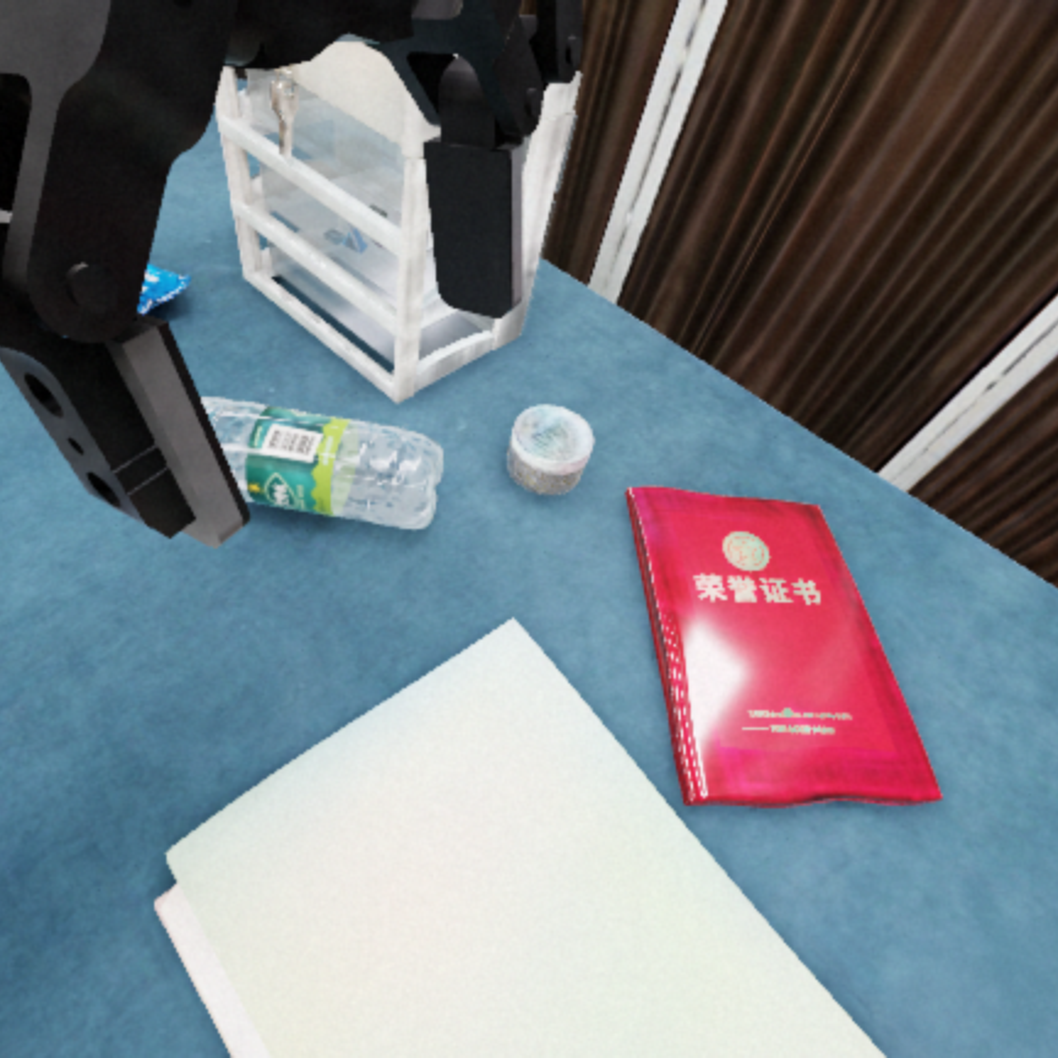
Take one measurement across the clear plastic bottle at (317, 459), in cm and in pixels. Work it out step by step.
Real size ≈ 6.1 cm
Edge pixels: (309, 511), (325, 416)
Apparent size = √((325 - 309)² + (511 - 416)²) = 96 px
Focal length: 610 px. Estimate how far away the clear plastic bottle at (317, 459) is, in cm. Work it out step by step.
Depth = focal length · real size / apparent size = 610 · 6.1 / 96 = 38.8 cm
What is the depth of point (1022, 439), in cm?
71.3
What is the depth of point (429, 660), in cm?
37.0
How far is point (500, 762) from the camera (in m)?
0.33
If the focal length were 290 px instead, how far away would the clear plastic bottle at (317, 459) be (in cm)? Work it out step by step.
Depth = focal length · real size / apparent size = 290 · 6.1 / 96 = 18.4 cm
